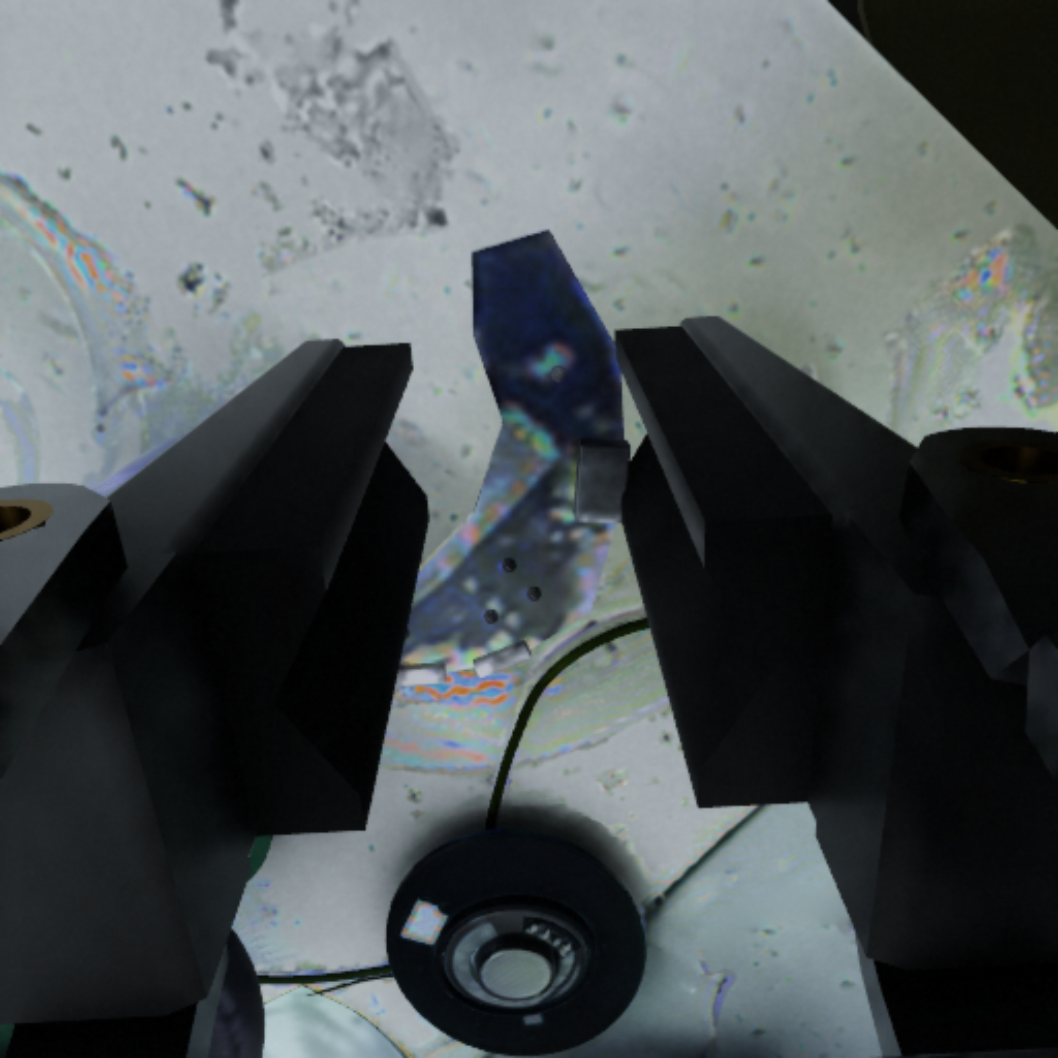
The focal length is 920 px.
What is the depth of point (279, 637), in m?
0.057
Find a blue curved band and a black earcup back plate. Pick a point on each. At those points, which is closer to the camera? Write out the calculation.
Blue curved band: pixel (569, 364), depth ≈ 10.3 cm
Black earcup back plate: pixel (492, 955), depth ≈ 25.5 cm
Comparison: 10.3 < 25.5
Closer to the camera: blue curved band
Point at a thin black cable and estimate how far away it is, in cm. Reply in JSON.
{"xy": [496, 794], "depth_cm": 25.3}
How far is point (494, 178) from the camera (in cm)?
19.1
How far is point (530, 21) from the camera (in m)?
0.179
